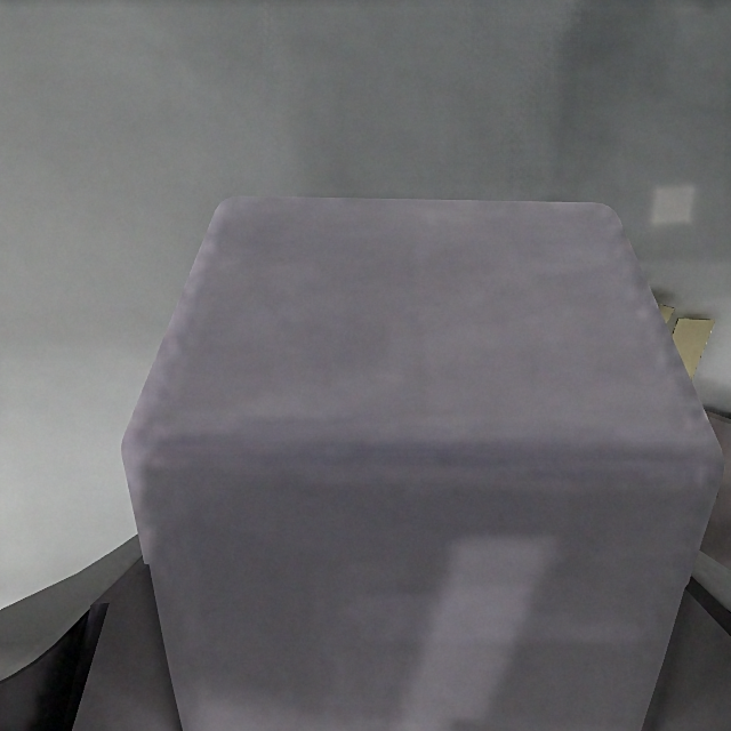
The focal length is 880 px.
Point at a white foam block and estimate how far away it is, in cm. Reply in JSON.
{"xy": [495, 479], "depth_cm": 9.8}
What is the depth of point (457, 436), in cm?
9.8
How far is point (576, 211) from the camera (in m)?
0.144
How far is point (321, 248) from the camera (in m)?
0.134
